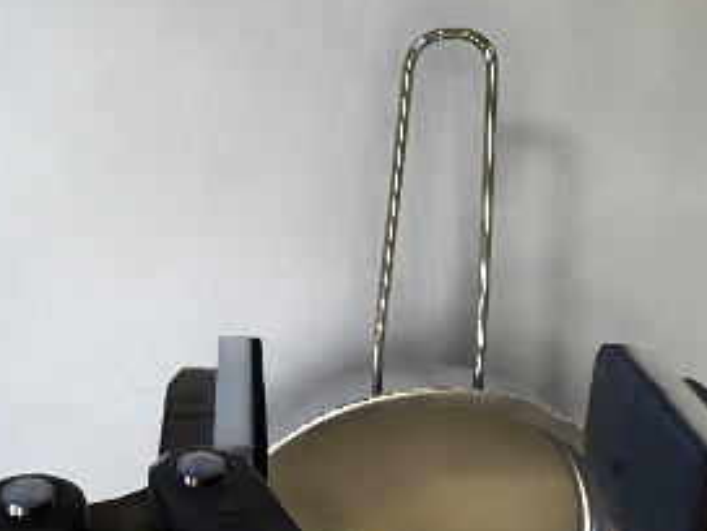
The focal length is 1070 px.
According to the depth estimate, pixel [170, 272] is 23.0 cm from the camera.
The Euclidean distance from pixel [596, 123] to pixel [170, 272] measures 9.4 cm.
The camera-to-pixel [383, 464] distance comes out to 24.9 cm.
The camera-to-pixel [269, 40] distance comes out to 21.6 cm.
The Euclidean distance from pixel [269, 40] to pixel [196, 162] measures 2.9 cm.
